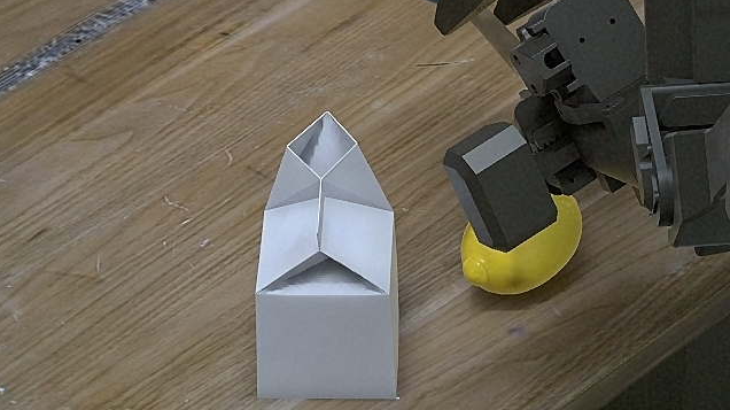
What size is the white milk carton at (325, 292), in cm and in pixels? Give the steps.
Real size: about 16.1 cm
Endpoints: (324, 112), (327, 398)
Apparent size = sqrt((327 - 324)^2 + (398 - 112)^2) = 286 px
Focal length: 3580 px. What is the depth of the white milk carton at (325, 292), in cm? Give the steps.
Distance from the camera = focal length * real size / apparent size = 3580 * 16.1 / 286 = 201.5 cm
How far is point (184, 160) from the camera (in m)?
2.212
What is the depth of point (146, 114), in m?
2.254
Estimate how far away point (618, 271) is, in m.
2.111
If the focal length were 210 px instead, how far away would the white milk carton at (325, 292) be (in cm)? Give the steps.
Distance from the camera = focal length * real size / apparent size = 210 * 16.1 / 286 = 11.8 cm
